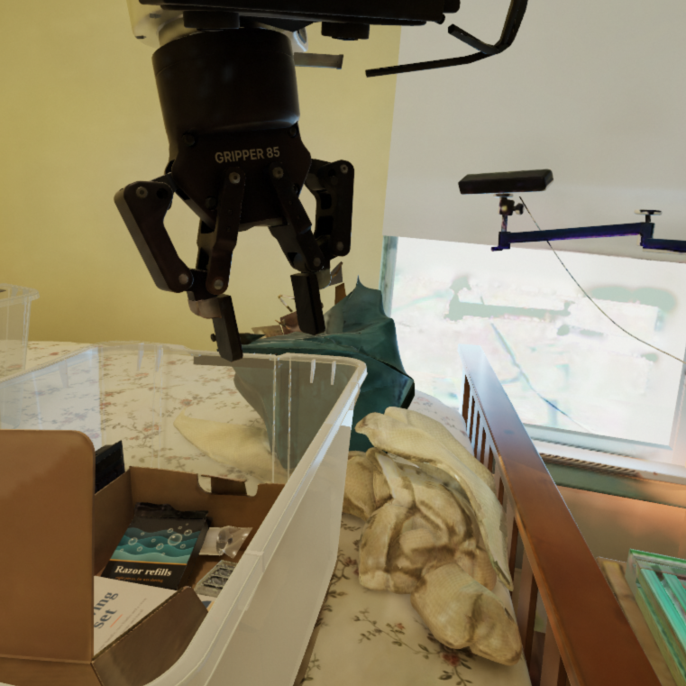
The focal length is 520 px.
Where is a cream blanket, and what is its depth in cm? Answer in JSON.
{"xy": [408, 531], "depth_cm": 66.7}
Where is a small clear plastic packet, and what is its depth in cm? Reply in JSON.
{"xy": [222, 540], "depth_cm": 66.8}
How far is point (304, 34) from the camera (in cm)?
34.4
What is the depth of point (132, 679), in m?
0.250
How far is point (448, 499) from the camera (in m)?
0.663
